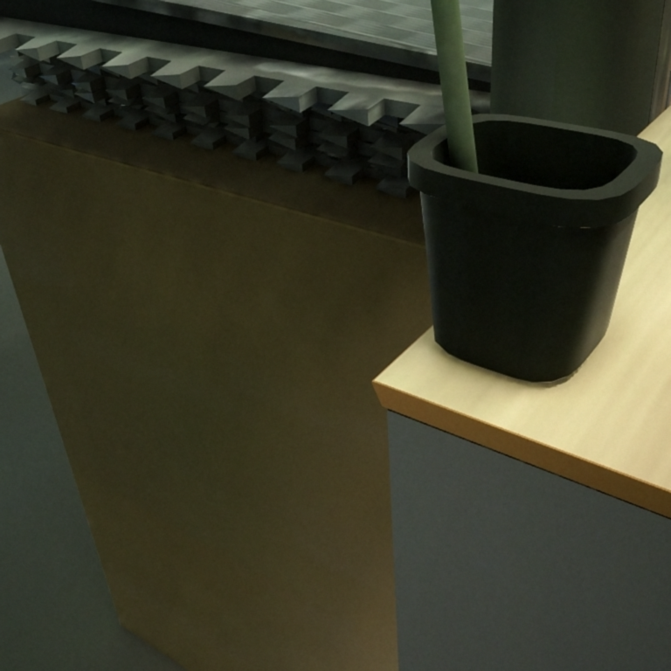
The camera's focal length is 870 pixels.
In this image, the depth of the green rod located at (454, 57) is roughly 9 inches.
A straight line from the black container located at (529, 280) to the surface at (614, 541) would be 3 inches long.
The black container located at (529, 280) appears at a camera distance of 8 inches.
